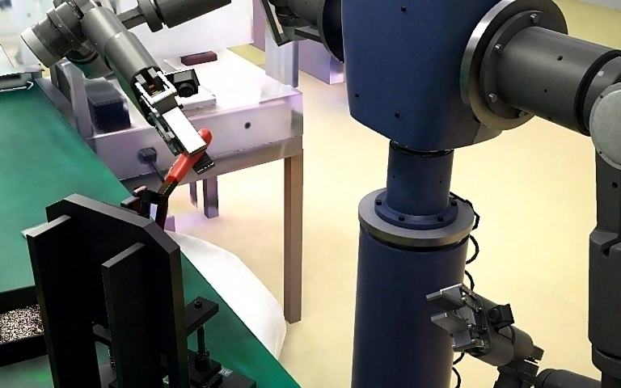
### depth from camera for the black press machine @ (102, 248)
(in m) Digits only.
0.72

### Depth reading at the point at (265, 246)? (in m) Digits only.
2.67

### Report the depth value at the point at (382, 367). (in m) Digits only.
1.25

### Camera-to-point at (45, 152) range? (in m) Digits only.
1.49

### From where this photo was taken, how far away is the point at (30, 36)? (in m) Digits only.
0.97

